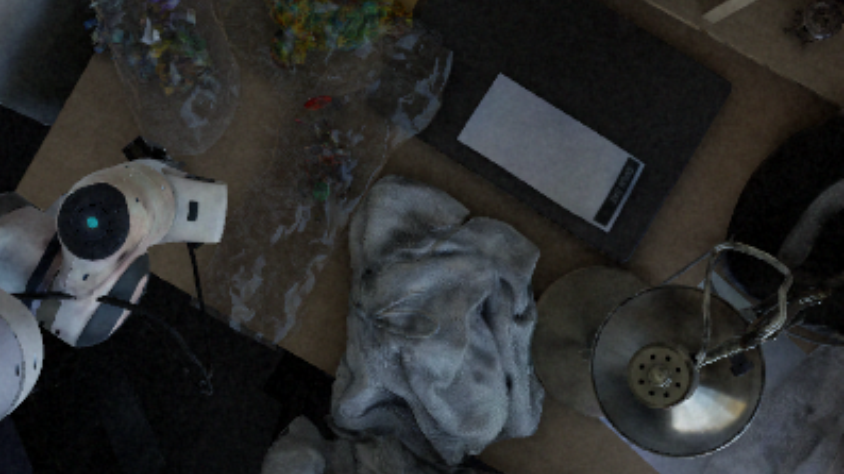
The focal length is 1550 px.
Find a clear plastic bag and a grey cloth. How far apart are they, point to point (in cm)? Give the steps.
Clear plastic bag: pixel (315, 209), depth ≈ 178.1 cm
Grey cloth: pixel (411, 317), depth ≈ 170.3 cm
Offset in the image plane ≈ 15.4 cm
Depth offset = 178.1 - 170.3 = 7.8 cm
Distance = sqrt(offset in the image plane^2 + depth offset^2) = sqrt(15.4^2 + 7.8^2) = 17.3 cm
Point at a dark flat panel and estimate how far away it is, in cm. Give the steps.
Pixel: (560, 45)
Edge pixels: (494, 186), (605, 4)
Size in the image = sqrt((605 - 494)^2 + (186 - 4)^2) = 213 px
Real size ≈ 25.1 cm
Distance = focal length * real size / size in the image = 1550 * 25.1 / 213 = 182.7 cm
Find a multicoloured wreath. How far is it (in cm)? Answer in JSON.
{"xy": [296, 7], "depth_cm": 174.9}
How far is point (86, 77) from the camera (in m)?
1.830
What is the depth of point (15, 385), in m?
1.243
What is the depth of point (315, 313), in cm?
179.9
